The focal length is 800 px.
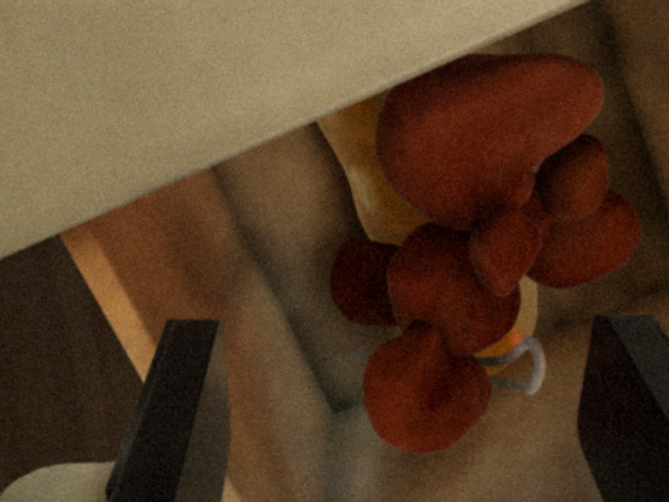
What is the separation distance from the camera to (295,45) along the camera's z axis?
0.102 meters

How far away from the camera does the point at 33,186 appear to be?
0.109 meters

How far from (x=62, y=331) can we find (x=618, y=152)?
16.4cm

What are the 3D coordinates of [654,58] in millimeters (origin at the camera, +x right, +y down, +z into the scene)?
(67, -40, 166)

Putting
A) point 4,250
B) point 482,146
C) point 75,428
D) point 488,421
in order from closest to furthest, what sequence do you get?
point 4,250
point 482,146
point 488,421
point 75,428

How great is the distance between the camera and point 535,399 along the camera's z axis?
189 mm

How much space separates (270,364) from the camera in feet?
0.611

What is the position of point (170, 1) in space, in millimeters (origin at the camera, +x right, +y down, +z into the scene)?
(-21, -31, 101)

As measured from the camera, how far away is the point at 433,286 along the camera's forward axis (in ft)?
0.497

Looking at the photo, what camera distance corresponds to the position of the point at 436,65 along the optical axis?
0.103 m

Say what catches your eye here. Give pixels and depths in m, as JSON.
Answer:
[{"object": "plush toy", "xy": [477, 108], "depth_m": 0.137}]

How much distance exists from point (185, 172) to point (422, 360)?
0.203ft

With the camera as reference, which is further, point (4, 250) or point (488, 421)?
point (488, 421)

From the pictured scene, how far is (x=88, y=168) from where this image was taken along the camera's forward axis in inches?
4.24

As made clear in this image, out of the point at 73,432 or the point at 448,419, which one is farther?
the point at 73,432

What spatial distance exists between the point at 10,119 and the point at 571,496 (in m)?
0.120

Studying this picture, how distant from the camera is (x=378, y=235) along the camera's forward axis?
0.191 m

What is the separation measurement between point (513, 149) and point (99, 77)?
7.1 cm
